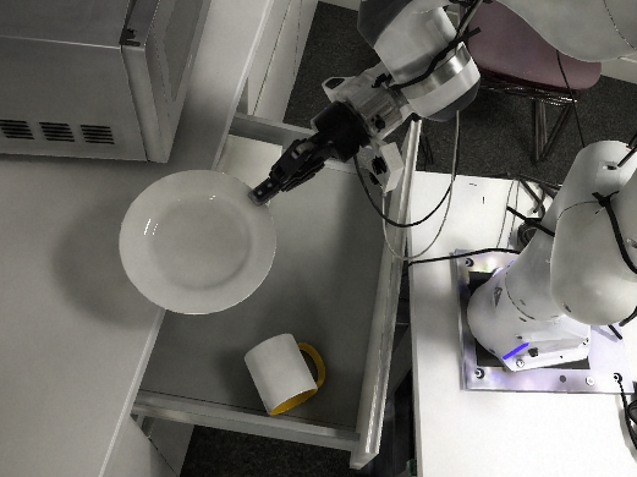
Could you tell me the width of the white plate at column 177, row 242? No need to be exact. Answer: 7 inches
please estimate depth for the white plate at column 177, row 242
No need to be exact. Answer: 30 inches
